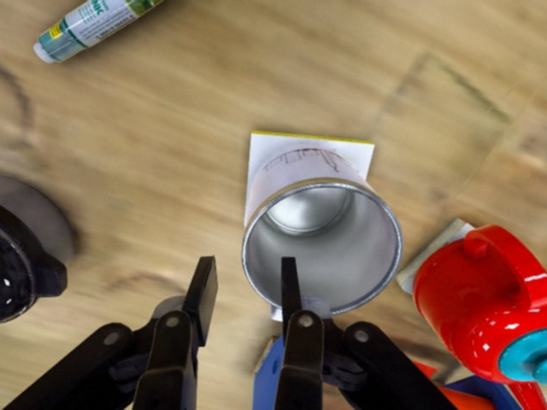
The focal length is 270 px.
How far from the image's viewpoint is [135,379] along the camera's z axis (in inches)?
3.72

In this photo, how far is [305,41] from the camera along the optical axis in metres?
0.202

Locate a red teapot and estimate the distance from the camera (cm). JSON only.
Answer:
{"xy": [491, 308], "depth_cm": 20.3}

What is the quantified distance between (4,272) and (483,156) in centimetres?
39.6

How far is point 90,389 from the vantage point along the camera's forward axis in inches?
3.49

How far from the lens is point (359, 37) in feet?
0.662

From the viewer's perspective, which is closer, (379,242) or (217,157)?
(379,242)

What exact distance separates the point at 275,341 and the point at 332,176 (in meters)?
0.255

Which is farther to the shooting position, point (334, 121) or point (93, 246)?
point (93, 246)

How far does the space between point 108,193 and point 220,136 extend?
0.119 metres

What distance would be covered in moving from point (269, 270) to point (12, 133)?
24.4 centimetres

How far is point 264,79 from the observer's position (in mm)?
213

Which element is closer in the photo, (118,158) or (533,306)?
(533,306)

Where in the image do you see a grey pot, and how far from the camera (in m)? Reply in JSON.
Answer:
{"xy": [44, 244], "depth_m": 0.227}

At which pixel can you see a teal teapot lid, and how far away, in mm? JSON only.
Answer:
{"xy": [526, 362], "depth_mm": 202}

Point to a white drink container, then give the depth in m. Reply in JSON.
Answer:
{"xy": [318, 194], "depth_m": 0.231}

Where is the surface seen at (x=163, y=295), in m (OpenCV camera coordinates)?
(-0.122, 0.100, 0.302)

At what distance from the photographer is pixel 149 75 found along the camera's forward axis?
21.0 cm

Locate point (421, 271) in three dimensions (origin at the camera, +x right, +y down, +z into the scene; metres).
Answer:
(0.142, 0.063, 0.265)

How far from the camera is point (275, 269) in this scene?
0.194 m

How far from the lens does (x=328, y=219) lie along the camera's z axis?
0.798 feet
